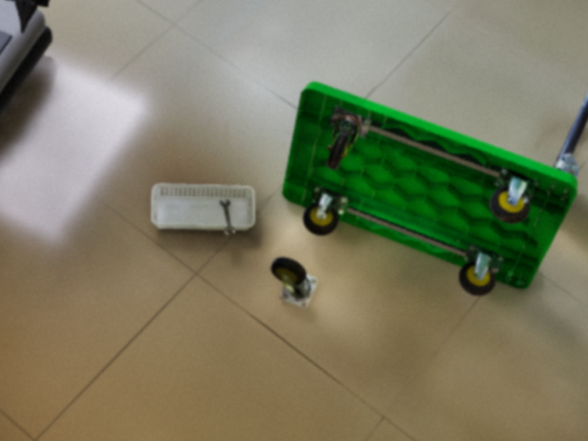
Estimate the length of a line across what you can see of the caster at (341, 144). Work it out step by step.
Actual span: about 14.6 cm
Opposite edges: (334, 168), (353, 112)
Span in the image = sqrt((353 - 334)^2 + (168 - 112)^2) = 59 px
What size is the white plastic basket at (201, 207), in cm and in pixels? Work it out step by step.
Actual span: about 27.9 cm
Opposite edges: (151, 205), (254, 208)
Span in the image = sqrt((254 - 151)^2 + (208 - 205)^2) = 103 px
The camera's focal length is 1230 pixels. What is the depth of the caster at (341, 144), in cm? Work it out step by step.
Depth = focal length * actual span / span in the image = 1230 * 14.6 / 59 = 304.4 cm
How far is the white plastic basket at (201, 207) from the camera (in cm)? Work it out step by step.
Depth = focal length * actual span / span in the image = 1230 * 27.9 / 103 = 333.2 cm
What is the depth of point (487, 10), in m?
3.787
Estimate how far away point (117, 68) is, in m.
3.603
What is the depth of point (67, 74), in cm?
358.5
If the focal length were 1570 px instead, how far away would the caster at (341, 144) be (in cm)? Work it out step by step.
Depth = focal length * actual span / span in the image = 1570 * 14.6 / 59 = 388.5 cm
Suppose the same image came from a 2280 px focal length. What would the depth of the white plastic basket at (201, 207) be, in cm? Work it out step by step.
Depth = focal length * actual span / span in the image = 2280 * 27.9 / 103 = 617.6 cm
